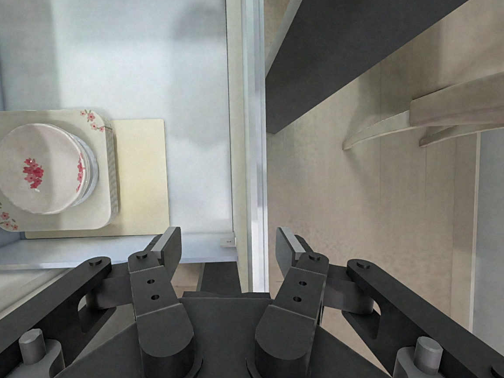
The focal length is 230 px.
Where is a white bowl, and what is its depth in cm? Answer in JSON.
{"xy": [52, 178], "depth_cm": 45.6}
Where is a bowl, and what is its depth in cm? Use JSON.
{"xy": [86, 180], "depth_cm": 41.9}
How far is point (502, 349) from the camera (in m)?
0.895
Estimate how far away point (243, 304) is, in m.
0.076
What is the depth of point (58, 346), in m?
0.068
